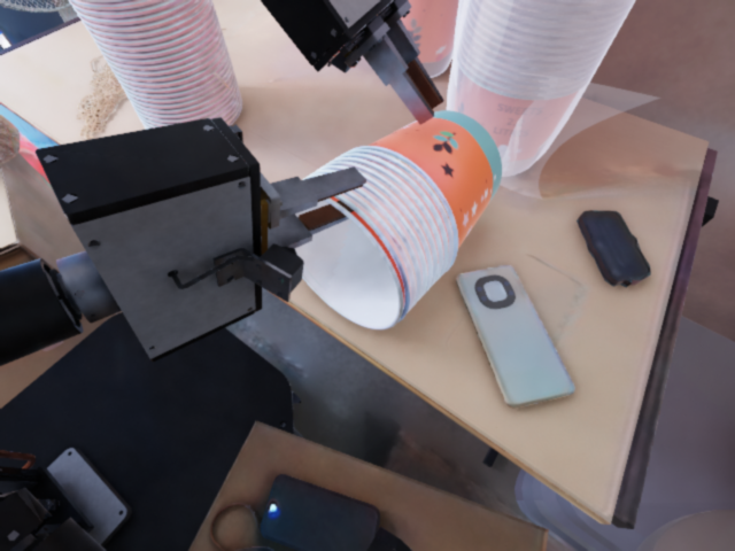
What is the distance between the camera and the phone seen at <536, 357> (cm)?
39.4 cm.

Determine whether the black power bank seen at <311, 518> is positioned at a distance of less than 100 cm from the camera. Write 1 for yes and 0 for no.
1

Distance between point <87, 20> and the phone seen at <536, 357> please
In cm, please.
66.3 cm.

